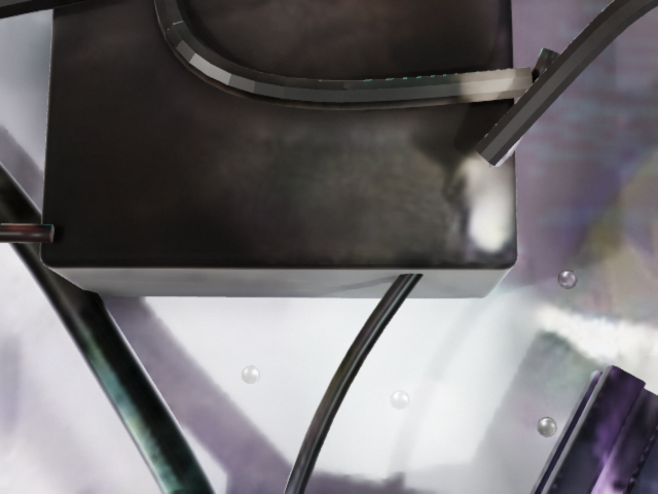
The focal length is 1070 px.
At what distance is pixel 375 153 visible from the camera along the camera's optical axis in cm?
24.4

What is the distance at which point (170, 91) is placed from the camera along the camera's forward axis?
248mm

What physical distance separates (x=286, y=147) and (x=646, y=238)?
0.109m

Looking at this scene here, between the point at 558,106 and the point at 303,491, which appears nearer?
the point at 303,491

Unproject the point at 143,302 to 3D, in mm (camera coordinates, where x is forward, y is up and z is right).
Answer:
(292, -15, -51)

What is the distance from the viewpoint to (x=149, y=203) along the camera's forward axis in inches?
9.60

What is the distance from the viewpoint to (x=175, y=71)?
249 millimetres

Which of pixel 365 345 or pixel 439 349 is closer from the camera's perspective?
pixel 365 345

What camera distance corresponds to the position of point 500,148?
0.764 feet

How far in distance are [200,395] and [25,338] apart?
5.1cm

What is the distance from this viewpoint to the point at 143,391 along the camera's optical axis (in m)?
0.266

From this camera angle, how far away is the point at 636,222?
0.960 feet

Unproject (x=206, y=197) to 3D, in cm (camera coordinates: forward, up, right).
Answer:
(24.4, 1.1, -2.8)

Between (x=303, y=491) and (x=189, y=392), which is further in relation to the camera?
(x=189, y=392)

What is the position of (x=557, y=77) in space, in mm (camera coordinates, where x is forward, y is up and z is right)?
(226, 36, 48)

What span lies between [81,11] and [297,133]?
0.195ft

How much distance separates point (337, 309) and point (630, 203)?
0.086 meters

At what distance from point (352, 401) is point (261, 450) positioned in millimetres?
27

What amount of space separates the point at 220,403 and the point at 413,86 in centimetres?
10.3

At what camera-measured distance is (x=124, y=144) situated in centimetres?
24.6

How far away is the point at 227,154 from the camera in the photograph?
245 mm
